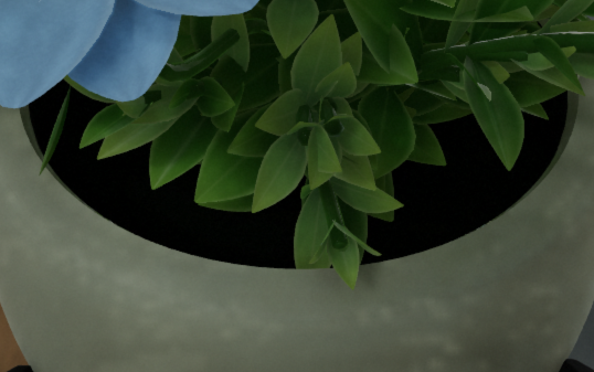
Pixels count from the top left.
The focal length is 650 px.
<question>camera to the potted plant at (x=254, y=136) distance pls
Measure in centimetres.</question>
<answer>6.9</answer>
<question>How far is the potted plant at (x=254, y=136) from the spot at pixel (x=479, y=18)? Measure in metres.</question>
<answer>0.028</answer>
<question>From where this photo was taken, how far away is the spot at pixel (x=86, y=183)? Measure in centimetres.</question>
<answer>10.0</answer>
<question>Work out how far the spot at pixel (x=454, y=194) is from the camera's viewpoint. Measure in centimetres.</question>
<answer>9.9</answer>
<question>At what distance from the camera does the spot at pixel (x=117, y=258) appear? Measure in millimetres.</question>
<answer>78</answer>
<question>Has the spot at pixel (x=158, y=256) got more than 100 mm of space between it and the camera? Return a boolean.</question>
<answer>False</answer>
